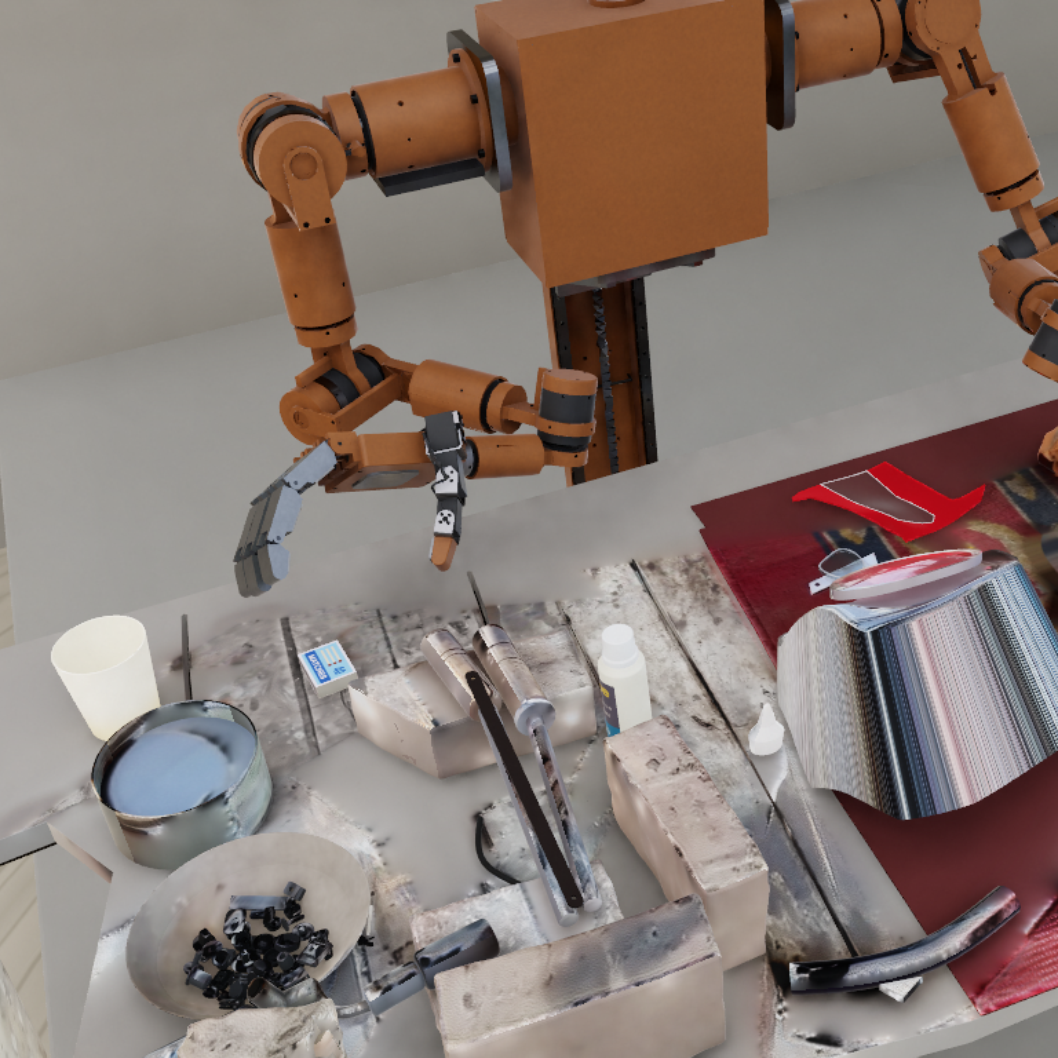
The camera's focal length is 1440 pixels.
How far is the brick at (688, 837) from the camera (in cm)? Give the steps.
Physical span ≈ 23.5 cm
Opposite edges: (620, 733), (765, 953)
Span in the image = √((765 - 620)² + (953 - 733)²) = 263 px
Depth = focal length · physical span / span in the image = 1440 · 23.5 / 263 = 128.7 cm
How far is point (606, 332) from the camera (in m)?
2.11
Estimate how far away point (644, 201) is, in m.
1.71
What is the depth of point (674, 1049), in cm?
116.0
